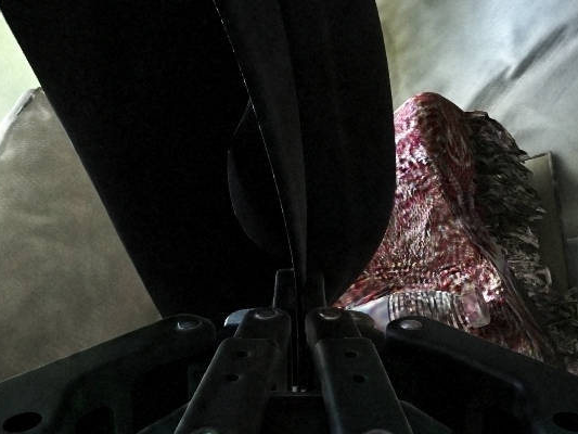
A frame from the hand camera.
### Let me check the distance from the spot at pixel (335, 215) to the spot at pixel (189, 131).
A. 6 in
B. 10 in
C. 17 in
A.

### Out of the spot at pixel (293, 41) and the spot at pixel (189, 131), which one is the farther away?
A. the spot at pixel (293, 41)
B. the spot at pixel (189, 131)
B.

### Camera-to-spot at pixel (117, 167) range?
A. 22 in
B. 13 in
B.

